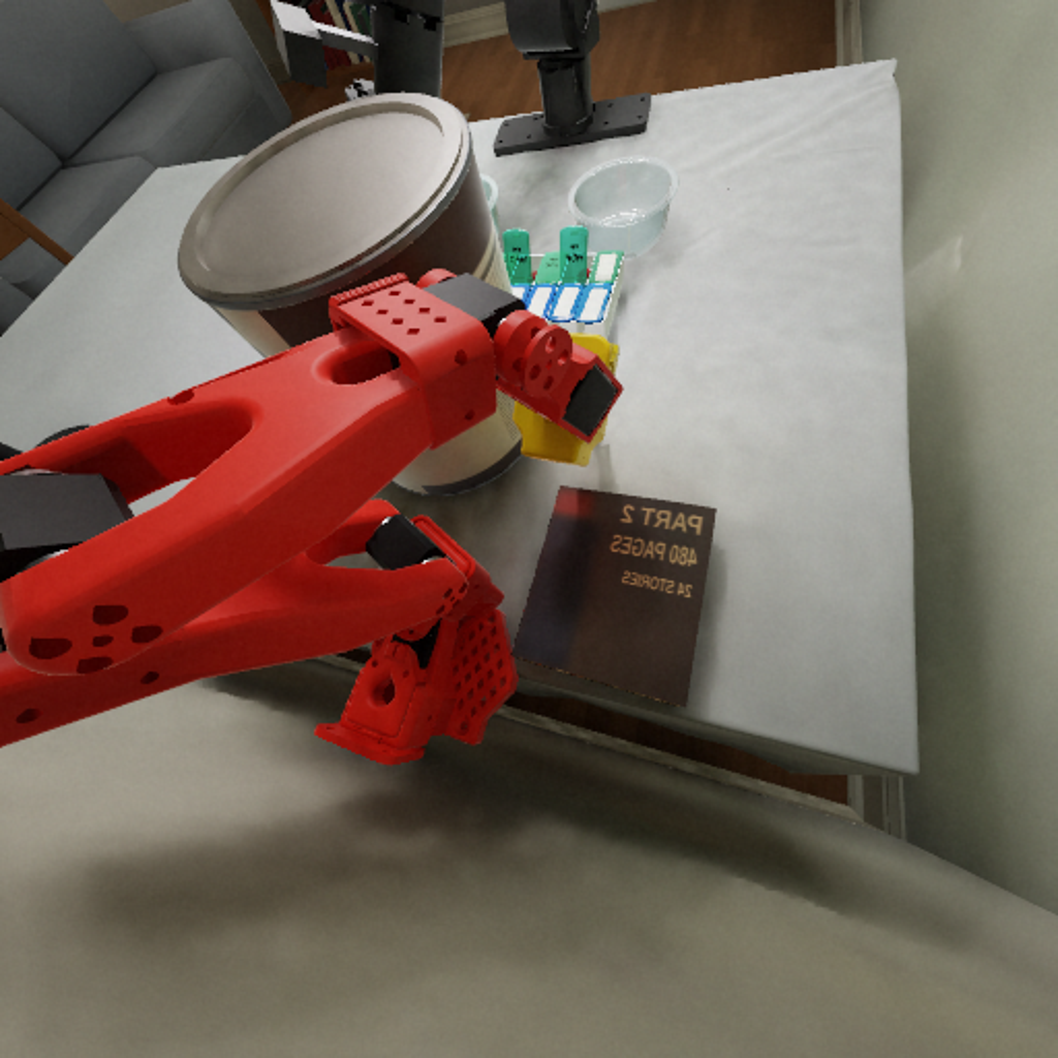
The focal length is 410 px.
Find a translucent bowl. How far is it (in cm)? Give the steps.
Position in the image: (616, 207)
Endpoints: (568, 196), (667, 213)
Span in the image = sqrt((667 - 568)**2 + (213 - 196)**2) = 100 px
Real span ~ 9.7 cm
Distance = focal length * real span / span in the image = 410 * 9.7 / 100 = 39.8 cm
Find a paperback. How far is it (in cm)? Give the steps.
Position in the image: (600, 610)
Endpoints: (598, 681), (627, 493)
Span in the image = sqrt((627 - 598)**2 + (681 - 493)**2) = 190 px
Real span ~ 12.6 cm
Distance = focal length * real span / span in the image = 410 * 12.6 / 190 = 27.2 cm
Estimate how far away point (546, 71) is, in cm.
47.3
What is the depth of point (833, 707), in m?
0.24
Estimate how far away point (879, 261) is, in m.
0.35
